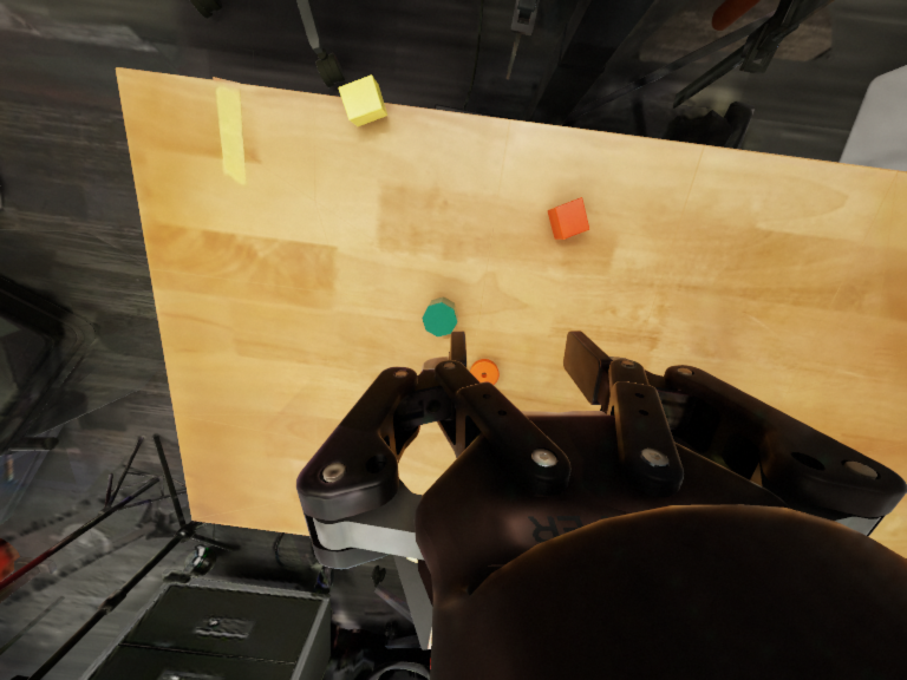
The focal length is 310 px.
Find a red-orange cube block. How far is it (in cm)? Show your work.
Position in the image: (573, 222)
Endpoints: (551, 226), (585, 213)
Size in the image = √((585 − 551)² + (226 − 213)²) = 36 px
Actual size ≈ 3.6 cm
Distance from the camera = focal length × actual size / size in the image = 310 × 3.6 / 36 = 31.0 cm
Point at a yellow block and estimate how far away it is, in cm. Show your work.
Position in the image: (369, 100)
Endpoints: (345, 107), (381, 95)
Size in the image = √((381 − 345)² + (107 − 95)²) = 38 px
Actual size ≈ 3.6 cm
Distance from the camera = focal length × actual size / size in the image = 310 × 3.6 / 38 = 29.4 cm
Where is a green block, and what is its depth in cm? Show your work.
Position in the image: (444, 320)
Endpoints: (432, 334), (449, 299)
Size in the image = √((449 − 432)² + (334 − 299)²) = 39 px
Actual size ≈ 4.7 cm
Distance from the camera = focal length × actual size / size in the image = 310 × 4.7 / 39 = 37.4 cm
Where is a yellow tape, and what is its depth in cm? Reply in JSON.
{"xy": [229, 111], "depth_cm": 32.4}
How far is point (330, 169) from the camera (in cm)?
33.7
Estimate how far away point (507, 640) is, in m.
0.04
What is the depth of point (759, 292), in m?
0.36
